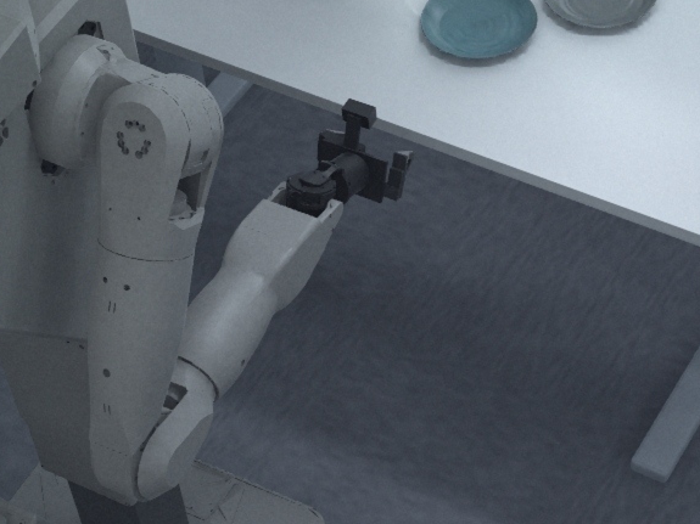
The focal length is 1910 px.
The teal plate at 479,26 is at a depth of 304cm.
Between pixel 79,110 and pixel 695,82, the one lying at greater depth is pixel 695,82.
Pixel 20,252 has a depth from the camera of 224cm.
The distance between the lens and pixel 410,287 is 369cm.
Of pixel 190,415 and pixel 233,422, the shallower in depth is pixel 190,415.
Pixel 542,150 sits 286cm from the camera.
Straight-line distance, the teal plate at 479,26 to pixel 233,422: 92cm.
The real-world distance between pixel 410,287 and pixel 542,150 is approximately 88cm.
